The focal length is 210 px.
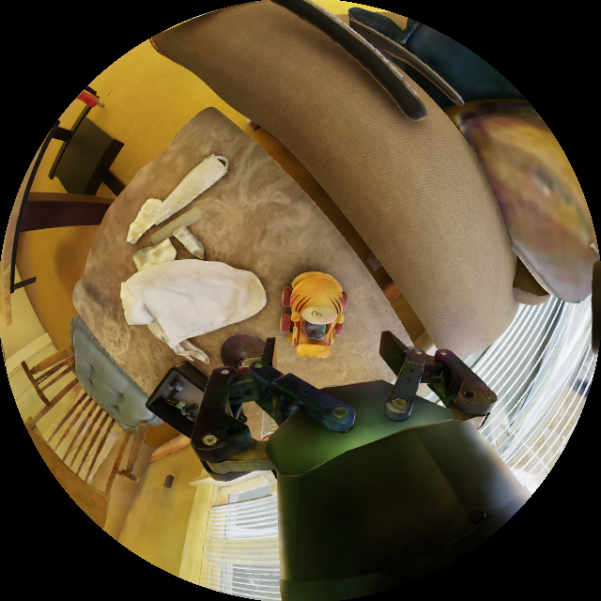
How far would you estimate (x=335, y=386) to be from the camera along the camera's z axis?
96mm

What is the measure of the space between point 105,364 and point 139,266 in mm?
485

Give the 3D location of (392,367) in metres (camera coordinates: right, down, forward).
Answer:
(0.068, 0.049, 0.138)

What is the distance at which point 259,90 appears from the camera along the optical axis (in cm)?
14.8

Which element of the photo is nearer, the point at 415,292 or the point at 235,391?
the point at 235,391

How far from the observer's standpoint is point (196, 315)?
0.28 m

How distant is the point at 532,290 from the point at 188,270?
0.50m

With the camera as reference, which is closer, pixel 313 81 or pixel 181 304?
pixel 313 81

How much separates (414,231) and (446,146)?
4.16 inches

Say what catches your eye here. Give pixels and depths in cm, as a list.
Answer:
- black container [174,417]: 35.2 cm
- chair [133,458]: 37.5 cm
- orange toy [310,315]: 26.8 cm
- off-white strip [202,181]: 25.8 cm
- white crumpled cloth [213,295]: 27.9 cm
- black remote control [412,107]: 10.2 cm

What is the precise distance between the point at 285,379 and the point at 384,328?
314 mm

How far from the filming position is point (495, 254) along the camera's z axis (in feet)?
0.59

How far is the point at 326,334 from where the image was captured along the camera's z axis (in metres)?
0.30

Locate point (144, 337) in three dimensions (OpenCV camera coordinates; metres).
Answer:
(-0.307, 0.073, 0.326)

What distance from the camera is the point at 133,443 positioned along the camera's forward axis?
1.374ft

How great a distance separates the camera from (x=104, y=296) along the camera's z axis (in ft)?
0.96

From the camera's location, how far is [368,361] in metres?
0.38

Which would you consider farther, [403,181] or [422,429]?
[403,181]
